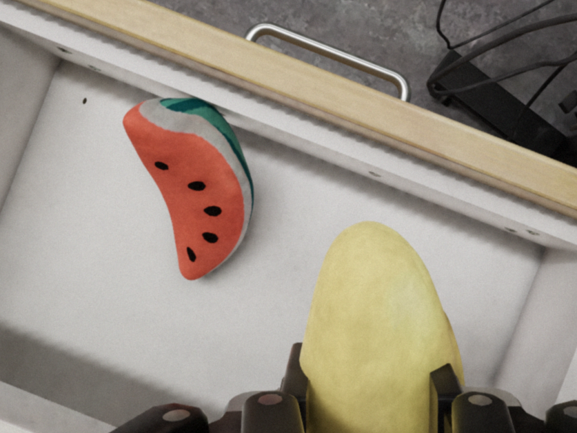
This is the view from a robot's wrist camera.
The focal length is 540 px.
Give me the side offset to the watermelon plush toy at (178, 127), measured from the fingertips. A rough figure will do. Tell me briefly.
Estimate: 9 centimeters to the left.
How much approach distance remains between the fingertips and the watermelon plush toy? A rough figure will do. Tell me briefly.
Around 13 centimeters forward.
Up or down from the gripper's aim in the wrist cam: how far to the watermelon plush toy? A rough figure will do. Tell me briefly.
About 8 centimeters up.
